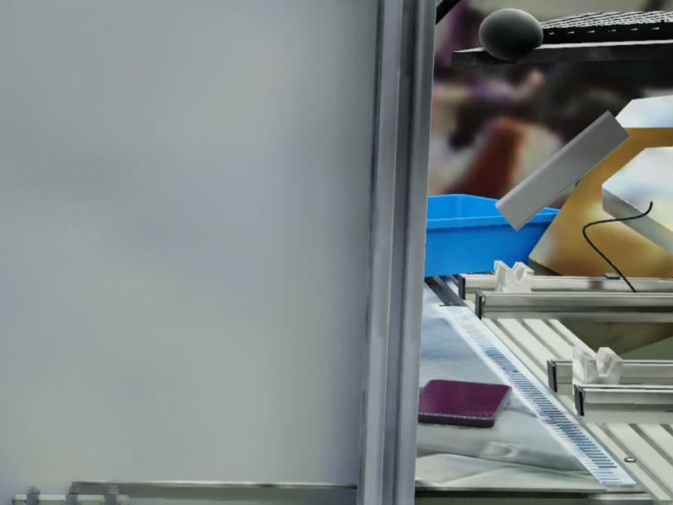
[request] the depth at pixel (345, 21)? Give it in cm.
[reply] 182 cm
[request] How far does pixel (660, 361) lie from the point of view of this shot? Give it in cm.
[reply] 232 cm
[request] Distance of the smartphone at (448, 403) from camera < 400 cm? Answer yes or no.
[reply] yes
